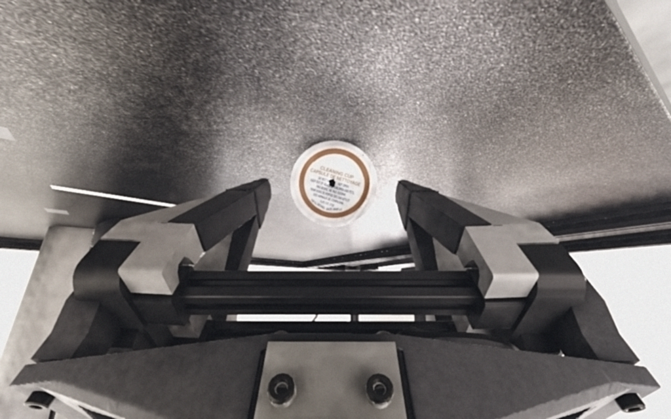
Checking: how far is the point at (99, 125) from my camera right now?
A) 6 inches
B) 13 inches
A
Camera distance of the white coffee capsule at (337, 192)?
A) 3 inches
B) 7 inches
B
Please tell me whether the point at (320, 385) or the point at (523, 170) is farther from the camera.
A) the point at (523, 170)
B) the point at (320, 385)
A
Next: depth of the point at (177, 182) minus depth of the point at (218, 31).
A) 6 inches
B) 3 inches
A
